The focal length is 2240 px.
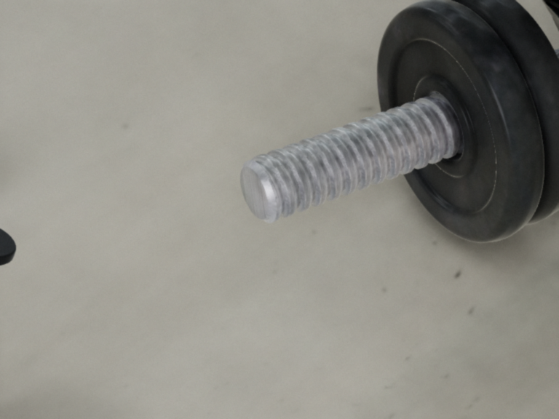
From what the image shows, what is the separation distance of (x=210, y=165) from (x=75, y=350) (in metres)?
0.10

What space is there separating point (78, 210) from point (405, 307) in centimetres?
13.6

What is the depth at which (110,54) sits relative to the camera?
93.1 centimetres

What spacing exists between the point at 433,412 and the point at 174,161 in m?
0.16

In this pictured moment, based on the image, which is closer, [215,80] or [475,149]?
[475,149]

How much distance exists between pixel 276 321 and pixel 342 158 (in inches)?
2.88

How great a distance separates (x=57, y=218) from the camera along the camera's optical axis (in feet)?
2.86

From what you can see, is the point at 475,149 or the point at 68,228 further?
the point at 68,228

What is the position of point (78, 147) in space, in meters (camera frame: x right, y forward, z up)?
(-0.080, 0.897, 0.025)

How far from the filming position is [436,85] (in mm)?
822

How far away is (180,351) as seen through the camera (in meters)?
0.83

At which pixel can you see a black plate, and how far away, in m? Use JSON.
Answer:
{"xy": [462, 201], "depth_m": 0.838}

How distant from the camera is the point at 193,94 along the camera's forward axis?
0.91m

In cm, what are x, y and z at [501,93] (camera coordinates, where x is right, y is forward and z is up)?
(7.8, 78.9, 4.1)

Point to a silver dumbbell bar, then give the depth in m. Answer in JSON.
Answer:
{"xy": [383, 134], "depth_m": 0.807}

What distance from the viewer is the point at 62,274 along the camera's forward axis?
85.3cm

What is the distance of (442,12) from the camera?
80.8cm

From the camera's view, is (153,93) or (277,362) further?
(153,93)

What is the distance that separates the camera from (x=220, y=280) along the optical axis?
2.783 feet
